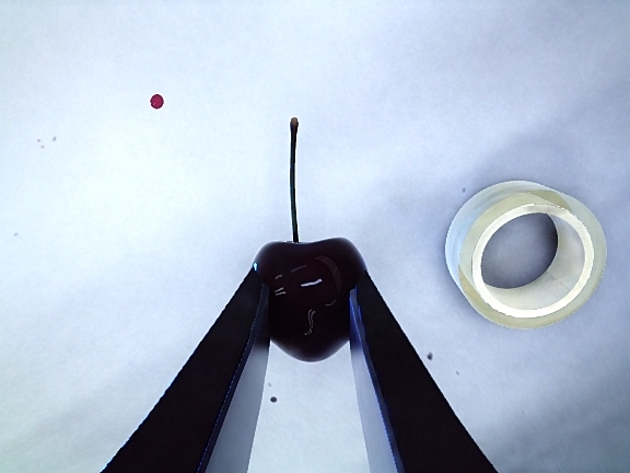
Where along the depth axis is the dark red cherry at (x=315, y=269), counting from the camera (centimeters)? About 10.0cm.
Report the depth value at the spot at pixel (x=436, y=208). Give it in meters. About 0.148m.
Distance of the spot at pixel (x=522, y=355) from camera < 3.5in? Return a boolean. False
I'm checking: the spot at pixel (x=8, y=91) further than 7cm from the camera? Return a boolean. True
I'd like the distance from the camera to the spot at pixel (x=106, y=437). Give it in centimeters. Somewhere near 17.5cm.
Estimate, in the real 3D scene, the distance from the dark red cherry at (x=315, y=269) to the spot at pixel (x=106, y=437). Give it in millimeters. About 126mm, straight-line.
